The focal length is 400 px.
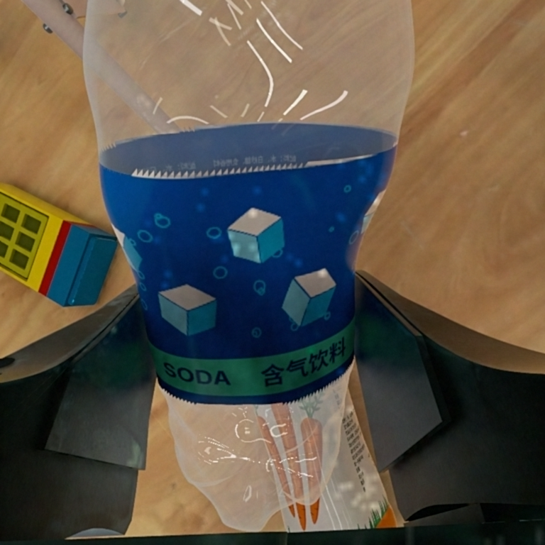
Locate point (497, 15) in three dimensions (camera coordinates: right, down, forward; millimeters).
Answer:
(142, -163, 256)

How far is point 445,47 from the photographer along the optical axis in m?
0.266

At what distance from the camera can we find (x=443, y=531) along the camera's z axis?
0.230ft

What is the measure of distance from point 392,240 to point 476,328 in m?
0.076

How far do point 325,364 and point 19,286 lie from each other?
36.3 cm

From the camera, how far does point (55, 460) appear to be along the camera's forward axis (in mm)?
73

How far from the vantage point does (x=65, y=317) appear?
363 mm

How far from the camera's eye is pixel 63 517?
7.6cm

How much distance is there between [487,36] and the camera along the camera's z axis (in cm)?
25.8

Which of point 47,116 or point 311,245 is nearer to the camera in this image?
point 311,245

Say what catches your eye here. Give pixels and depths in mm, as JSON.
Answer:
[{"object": "clear bottle", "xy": [185, 94], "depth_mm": 66}]

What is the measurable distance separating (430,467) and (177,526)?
297 millimetres

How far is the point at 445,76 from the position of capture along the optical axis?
26.5cm

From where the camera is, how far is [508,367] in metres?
0.062

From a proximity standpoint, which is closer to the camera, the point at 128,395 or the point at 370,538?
the point at 370,538

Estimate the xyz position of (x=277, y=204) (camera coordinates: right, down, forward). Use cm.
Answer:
(0.1, -1.5, 9.2)

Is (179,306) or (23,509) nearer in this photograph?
(23,509)

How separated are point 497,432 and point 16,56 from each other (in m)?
0.495
